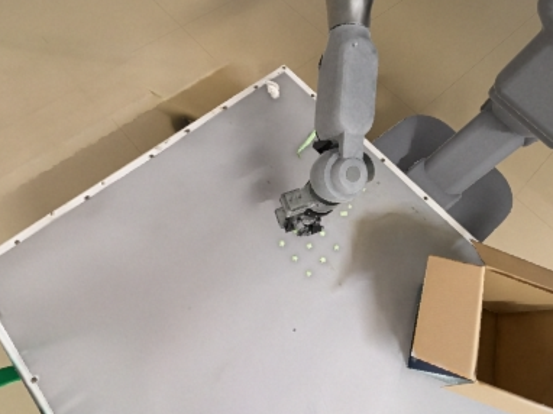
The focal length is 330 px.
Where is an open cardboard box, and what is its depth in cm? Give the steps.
Pixel: (550, 348)
Endpoints: (500, 409), (552, 270)
Size in pixels = √((552 - 500)² + (409 - 270)²) = 148 px
True size ≈ 29.3 cm
Depth = focal length × true size / size in pixels = 330 × 29.3 / 148 = 65.3 cm
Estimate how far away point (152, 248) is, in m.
0.80
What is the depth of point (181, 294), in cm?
77.0
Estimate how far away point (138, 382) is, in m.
0.69
